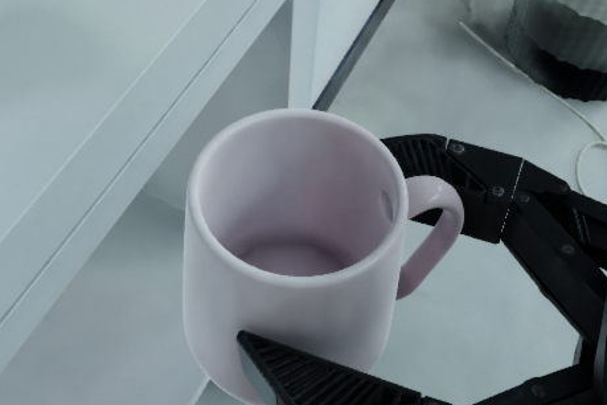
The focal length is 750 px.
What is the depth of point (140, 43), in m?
0.236
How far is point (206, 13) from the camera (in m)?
0.253
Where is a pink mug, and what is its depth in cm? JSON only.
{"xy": [314, 215], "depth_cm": 32.2}
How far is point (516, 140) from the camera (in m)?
1.896
